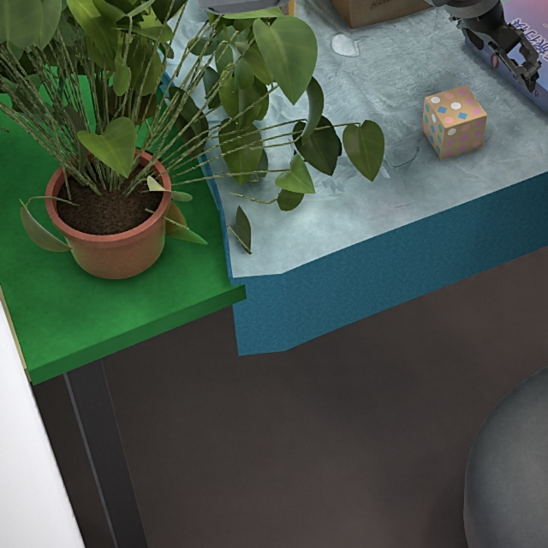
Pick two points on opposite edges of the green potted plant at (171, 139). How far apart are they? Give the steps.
Physical size ≈ 39.2 cm
Edges: (35, 139), (384, 139)
Size in pixels = 384 − 35 = 349 px
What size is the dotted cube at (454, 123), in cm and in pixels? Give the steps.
Physical size ≈ 7.7 cm
Edges: (444, 91), (464, 152)
Size in pixels = √((464 − 444)² + (152 − 91)²) = 64 px
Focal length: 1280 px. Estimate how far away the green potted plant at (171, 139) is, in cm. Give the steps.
Distance = focal length × physical size / size in pixels = 1280 × 39.2 / 349 = 143.8 cm
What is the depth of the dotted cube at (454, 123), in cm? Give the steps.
Distance = focal length × physical size / size in pixels = 1280 × 7.7 / 64 = 154.0 cm
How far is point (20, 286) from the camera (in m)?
1.462
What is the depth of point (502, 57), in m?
1.487
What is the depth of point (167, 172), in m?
1.436
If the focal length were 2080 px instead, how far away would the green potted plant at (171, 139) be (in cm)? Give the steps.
Distance = focal length × physical size / size in pixels = 2080 × 39.2 / 349 = 233.6 cm
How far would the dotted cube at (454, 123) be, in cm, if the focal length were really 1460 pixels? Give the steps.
Distance = focal length × physical size / size in pixels = 1460 × 7.7 / 64 = 175.7 cm
